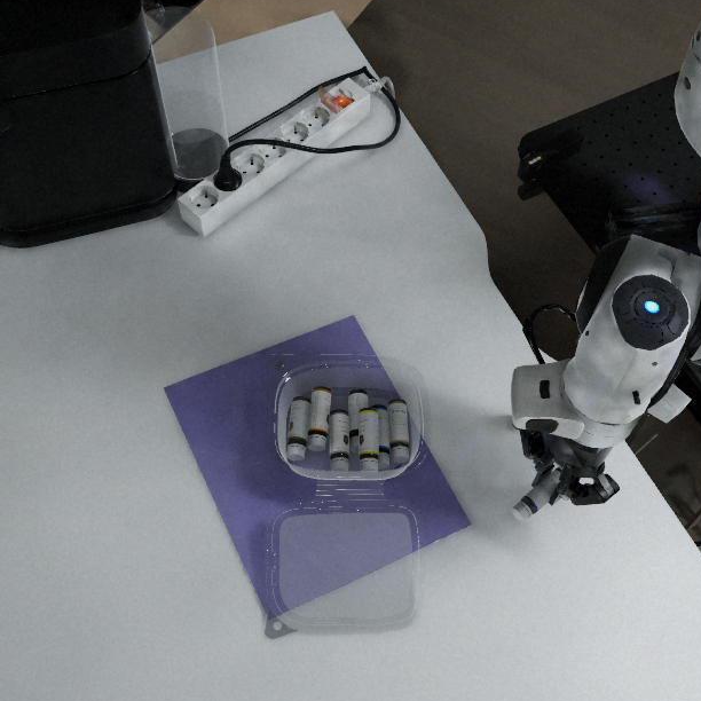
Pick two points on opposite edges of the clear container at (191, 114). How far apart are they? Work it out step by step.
Physical size ≈ 8.0 cm
Opposite edges: (161, 121), (223, 107)
Size in pixels = √((223 - 161)² + (121 - 107)²) = 64 px
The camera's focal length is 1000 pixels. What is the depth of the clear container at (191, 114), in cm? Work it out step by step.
Distance from the camera = focal length · physical size / size in pixels = 1000 · 8.0 / 64 = 125.0 cm
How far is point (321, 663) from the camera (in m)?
1.099
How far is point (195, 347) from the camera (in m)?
1.266
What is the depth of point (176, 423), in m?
1.216
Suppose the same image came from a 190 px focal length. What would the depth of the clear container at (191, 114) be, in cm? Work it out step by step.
Distance from the camera = focal length · physical size / size in pixels = 190 · 8.0 / 64 = 23.8 cm
